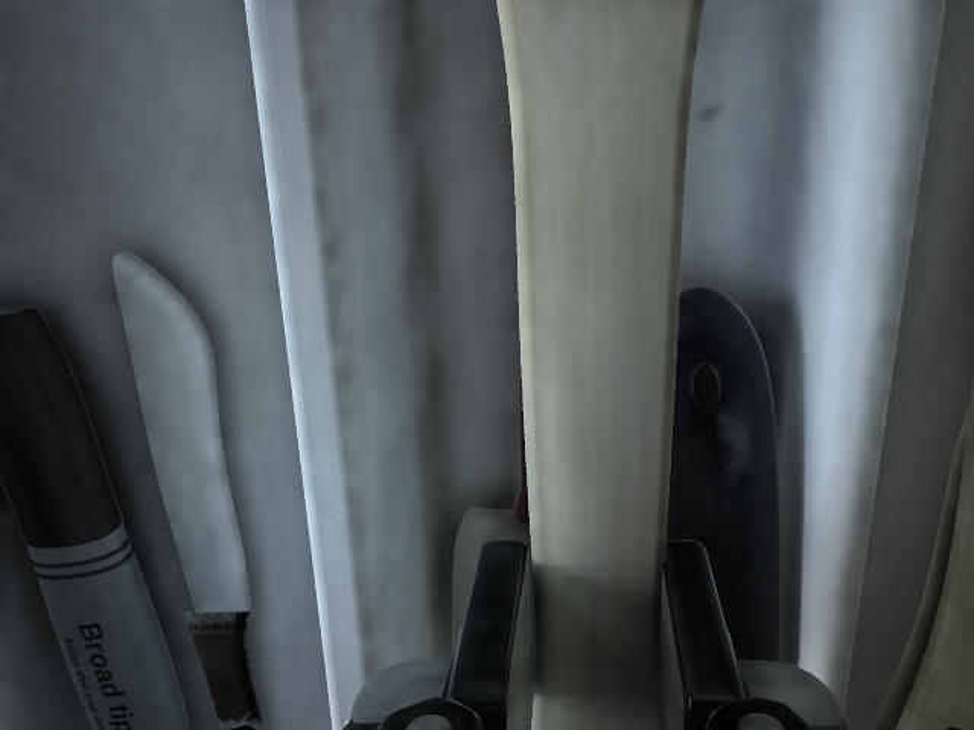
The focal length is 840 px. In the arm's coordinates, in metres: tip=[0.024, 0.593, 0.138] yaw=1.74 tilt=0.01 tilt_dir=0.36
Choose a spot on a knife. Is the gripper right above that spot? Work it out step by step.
Knife: at (183, 391)
Going straight down, the gripper lands at: (589, 459)
Gap right in the picture ≈ -0.086 m
Gap up in the picture ≈ 0.014 m
Picture right, in the arm's axes = (cos(yaw), sin(yaw)) = (cos(1.74), sin(1.74)) = (-0.168, 0.986)
Picture up, in the arm's axes = (-sin(yaw), cos(yaw)) = (-0.986, -0.168)
Move = gap right × picture right + gap up × picture up = -0.086 × (-0.168, 0.986) + 0.014 × (-0.986, -0.168) = (0.001, -0.087) m
New position = tip + move = (0.024, 0.593) + (0.001, -0.087) = (0.025, 0.506) m
Distance to move = √(0.001² + (-0.087)²) = 0.087 m
Lined up (within 0.02 m)? 0.087 ≥ 0.02, so no
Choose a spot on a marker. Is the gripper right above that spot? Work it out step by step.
Marker: at (113, 599)
Going straight down, the gripper lands at: (589, 459)
Gap right in the picture ≈ -0.109 m
Gap up in the picture ≈ -0.036 m
Picture right, in the arm's axes = (cos(yaw), sin(yaw)) = (cos(1.74), sin(1.74)) = (-0.168, 0.986)
Picture up, in the arm's axes = (-sin(yaw), cos(yaw)) = (-0.986, -0.168)
Move = gap right × picture right + gap up × picture up = -0.109 × (-0.168, 0.986) + (-0.036) × (-0.986, -0.168) = (0.054, -0.101) m
New position = tip + move = (0.024, 0.593) + (0.054, -0.101) = (0.078, 0.492) m
Distance to move = √(0.054² + (-0.101)²) = 0.115 m
Lined up (within 0.02 m)? 0.115 ≥ 0.02, so no
